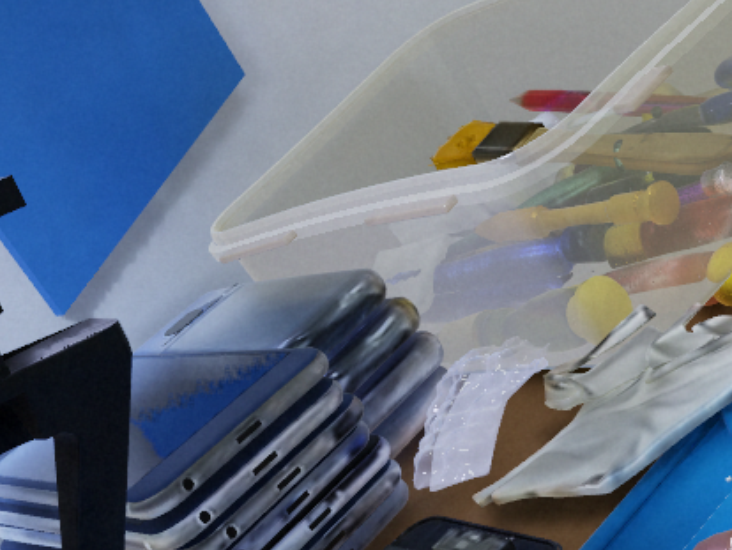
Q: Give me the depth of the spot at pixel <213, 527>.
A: Around 14.2 inches
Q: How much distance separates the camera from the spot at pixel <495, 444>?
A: Around 16.0 inches
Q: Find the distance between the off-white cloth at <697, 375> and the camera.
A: Around 13.8 inches
